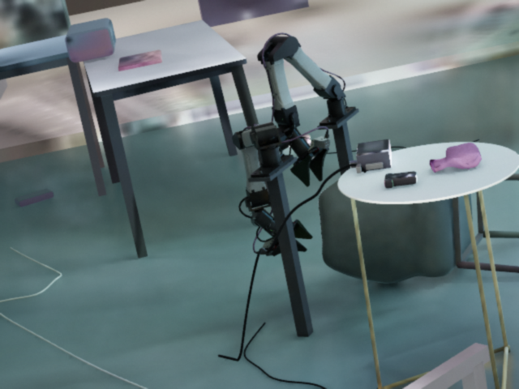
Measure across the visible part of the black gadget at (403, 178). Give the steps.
True span ≈ 8.9 cm
Opposite edges: (384, 181), (417, 177)
Span in pixels = √((417 - 384)² + (181 - 177)²) = 33 px
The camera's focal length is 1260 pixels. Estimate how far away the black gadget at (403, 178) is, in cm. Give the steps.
Depth = focal length · true span / span in pixels = 1260 · 8.9 / 33 = 339.8 cm
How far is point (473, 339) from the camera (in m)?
3.992
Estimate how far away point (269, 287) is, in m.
4.768
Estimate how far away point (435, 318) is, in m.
4.203
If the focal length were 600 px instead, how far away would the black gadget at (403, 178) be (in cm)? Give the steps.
Depth = focal length · true span / span in pixels = 600 · 8.9 / 33 = 161.8 cm
